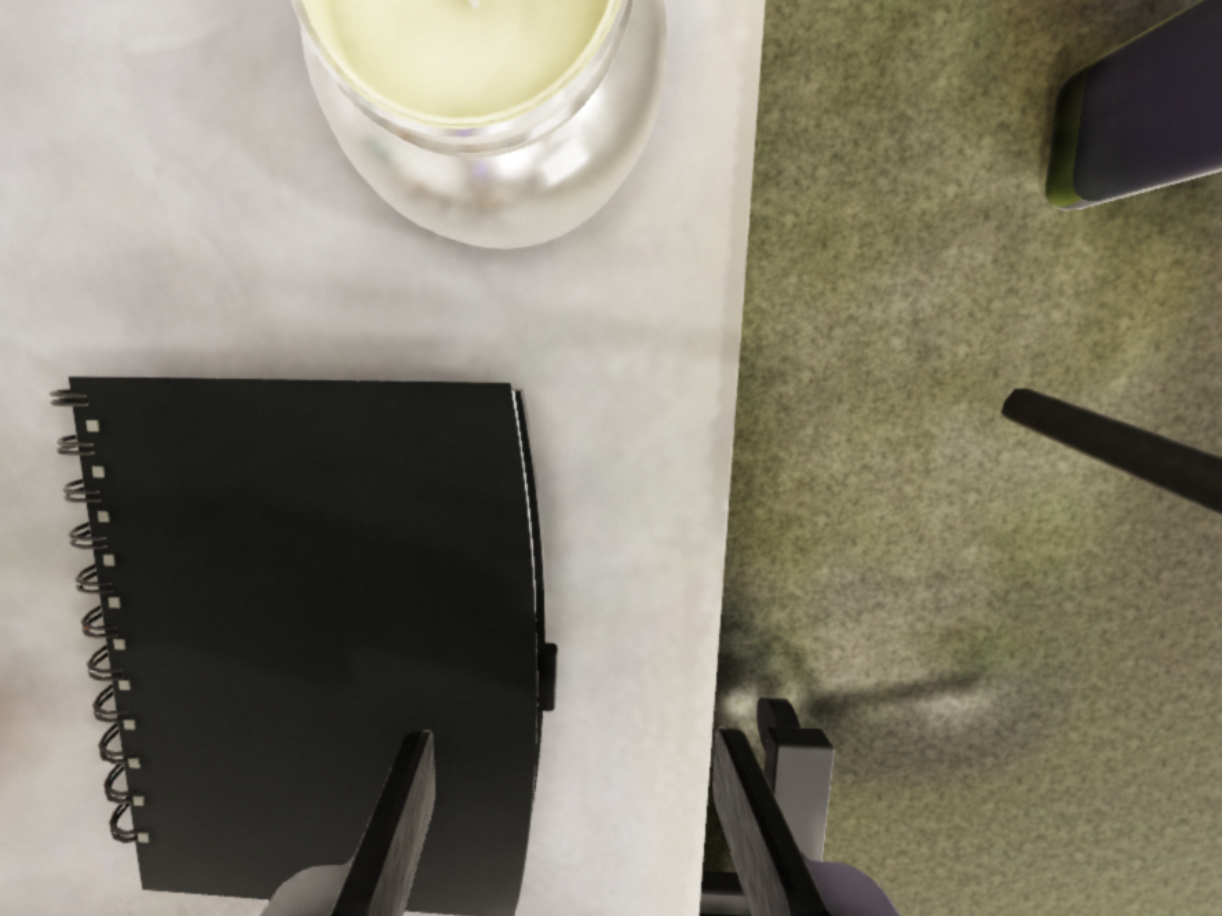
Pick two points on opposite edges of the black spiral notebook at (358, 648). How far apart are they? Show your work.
Actual size ≈ 14.2 cm
Edges: (104, 645), (557, 651)
Size in pixels = √((557 - 104)² + (651 - 645)²) = 453 px
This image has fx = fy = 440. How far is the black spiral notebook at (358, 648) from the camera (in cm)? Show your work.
Depth = focal length × actual size / size in pixels = 440 × 14.2 / 453 = 13.8 cm
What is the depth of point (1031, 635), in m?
0.62
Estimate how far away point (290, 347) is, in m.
0.15
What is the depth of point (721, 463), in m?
0.15
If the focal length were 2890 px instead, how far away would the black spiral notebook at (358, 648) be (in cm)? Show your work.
Depth = focal length × actual size / size in pixels = 2890 × 14.2 / 453 = 90.6 cm
